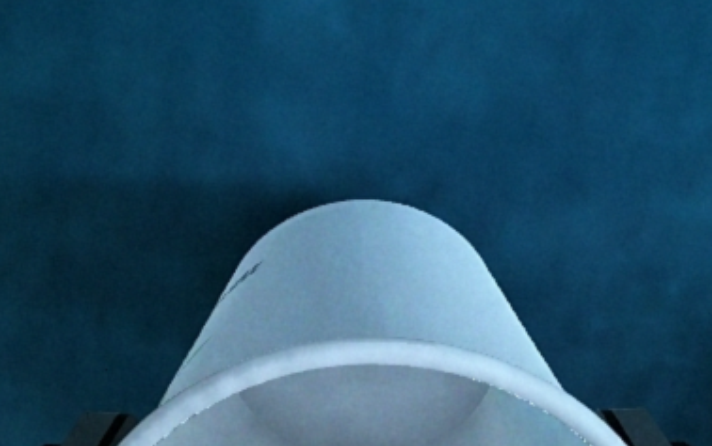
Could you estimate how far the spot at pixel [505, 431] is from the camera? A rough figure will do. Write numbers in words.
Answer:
Eighteen centimetres.
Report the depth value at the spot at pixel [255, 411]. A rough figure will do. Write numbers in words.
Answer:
Nineteen centimetres.
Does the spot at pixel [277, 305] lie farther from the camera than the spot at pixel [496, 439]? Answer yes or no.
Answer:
No.
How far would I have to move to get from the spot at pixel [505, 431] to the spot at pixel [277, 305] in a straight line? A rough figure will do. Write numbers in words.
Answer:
Seven centimetres.
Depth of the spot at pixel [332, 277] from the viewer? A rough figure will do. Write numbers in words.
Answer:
Fourteen centimetres.
